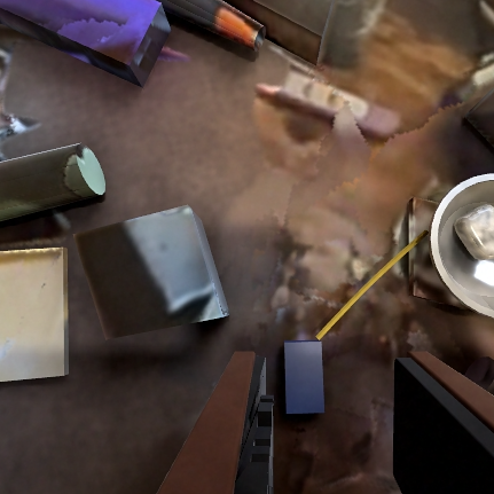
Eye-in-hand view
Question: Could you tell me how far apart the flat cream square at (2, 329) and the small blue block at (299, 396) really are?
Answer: 0.083 metres

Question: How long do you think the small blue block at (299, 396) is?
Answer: 0.019 metres

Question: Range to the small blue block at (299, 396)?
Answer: 0.085 metres

